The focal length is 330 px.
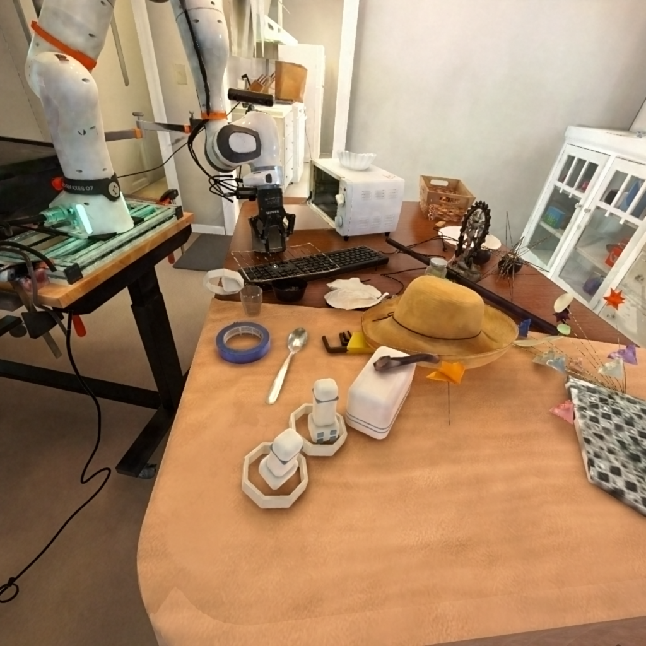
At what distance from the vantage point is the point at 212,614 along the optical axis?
35.0 centimetres

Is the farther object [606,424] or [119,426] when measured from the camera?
[119,426]

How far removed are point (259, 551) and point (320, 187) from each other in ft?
4.240

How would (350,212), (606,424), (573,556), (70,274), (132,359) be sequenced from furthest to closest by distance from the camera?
(132,359) → (350,212) → (70,274) → (606,424) → (573,556)

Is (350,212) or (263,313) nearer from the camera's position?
(263,313)

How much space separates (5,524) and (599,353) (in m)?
1.792

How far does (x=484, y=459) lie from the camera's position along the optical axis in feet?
1.698

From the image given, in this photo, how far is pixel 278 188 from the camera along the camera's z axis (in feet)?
2.997

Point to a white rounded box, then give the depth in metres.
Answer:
(386, 398), 0.488 metres

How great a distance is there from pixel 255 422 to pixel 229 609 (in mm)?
238

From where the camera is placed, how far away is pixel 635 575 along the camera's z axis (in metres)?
0.404

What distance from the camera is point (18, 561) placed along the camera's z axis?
100.0 centimetres

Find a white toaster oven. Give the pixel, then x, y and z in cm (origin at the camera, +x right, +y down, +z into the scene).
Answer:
(376, 195), at (18.3, -43.4, 112.3)

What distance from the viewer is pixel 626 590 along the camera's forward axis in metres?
0.390

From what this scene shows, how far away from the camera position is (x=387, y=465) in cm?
49.9

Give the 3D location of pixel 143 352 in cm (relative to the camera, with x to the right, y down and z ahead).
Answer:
(-95.6, 15.6, 176.0)

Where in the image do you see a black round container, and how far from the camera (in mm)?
(277, 285), 870 mm

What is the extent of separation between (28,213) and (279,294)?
0.722 meters

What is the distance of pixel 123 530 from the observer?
1084mm

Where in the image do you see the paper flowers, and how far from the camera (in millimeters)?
(629,356), 627 millimeters

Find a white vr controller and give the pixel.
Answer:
[272, 469]

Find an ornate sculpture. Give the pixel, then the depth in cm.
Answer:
(469, 269), 99.4 cm

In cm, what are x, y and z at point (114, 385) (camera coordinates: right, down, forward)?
(-90.0, 27.1, 142.5)
